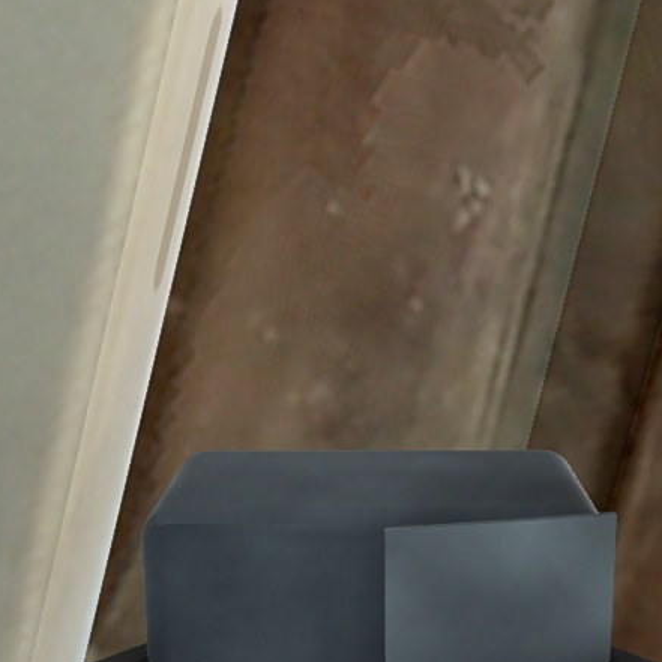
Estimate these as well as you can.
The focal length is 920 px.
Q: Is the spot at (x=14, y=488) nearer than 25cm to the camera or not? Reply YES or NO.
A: YES
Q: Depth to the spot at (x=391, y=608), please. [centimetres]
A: Around 9.5cm
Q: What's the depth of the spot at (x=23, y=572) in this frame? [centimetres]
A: Around 15.3cm
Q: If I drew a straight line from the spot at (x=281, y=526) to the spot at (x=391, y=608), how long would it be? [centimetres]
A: Around 1.5cm
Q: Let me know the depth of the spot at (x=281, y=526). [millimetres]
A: Around 99mm
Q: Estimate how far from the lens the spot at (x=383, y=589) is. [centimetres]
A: Around 9.9cm
